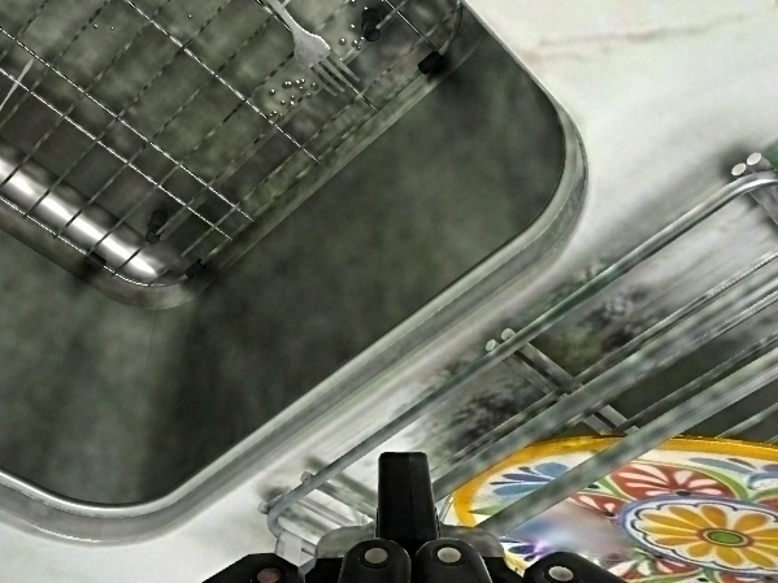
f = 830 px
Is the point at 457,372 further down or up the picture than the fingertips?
In the picture, the point at 457,372 appears further up.

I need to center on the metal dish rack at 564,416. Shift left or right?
From what I can see, right.

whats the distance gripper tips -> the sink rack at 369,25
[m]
The gap is 0.419m.

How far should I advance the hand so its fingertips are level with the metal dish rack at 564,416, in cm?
13.9cm from the fingertips.

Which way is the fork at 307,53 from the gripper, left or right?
Left!

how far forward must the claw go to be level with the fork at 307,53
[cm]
About 39.1cm, forward only.

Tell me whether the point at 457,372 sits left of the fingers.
no

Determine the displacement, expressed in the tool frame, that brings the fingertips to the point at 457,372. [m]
Move 0.038m right, 0.070m down and 0.244m forward.

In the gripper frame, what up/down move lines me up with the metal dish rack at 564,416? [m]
The gripper should go 0.046m down.

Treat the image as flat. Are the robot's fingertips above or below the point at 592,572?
The robot's fingertips appear above the point at 592,572 in the image.

